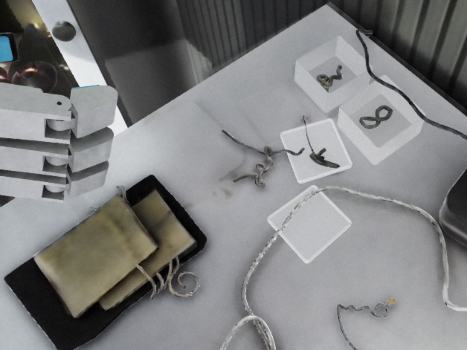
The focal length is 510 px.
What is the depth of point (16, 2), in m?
1.074
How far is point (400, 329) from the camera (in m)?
0.399
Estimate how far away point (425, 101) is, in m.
0.499
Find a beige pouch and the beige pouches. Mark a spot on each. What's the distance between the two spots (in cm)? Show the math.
Beige pouch: pixel (150, 215), depth ≈ 43.0 cm
Beige pouches: pixel (98, 256), depth ≈ 40.9 cm
Difference in the image plane ≈ 4.9 cm
Depth difference = 43.0 − 40.9 = 2.1 cm
Total distance = √(difference in the image plane² + depth difference²) = √(4.9² + 2.1²) = 5.3 cm
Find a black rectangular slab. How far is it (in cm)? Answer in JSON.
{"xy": [33, 293], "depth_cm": 41.0}
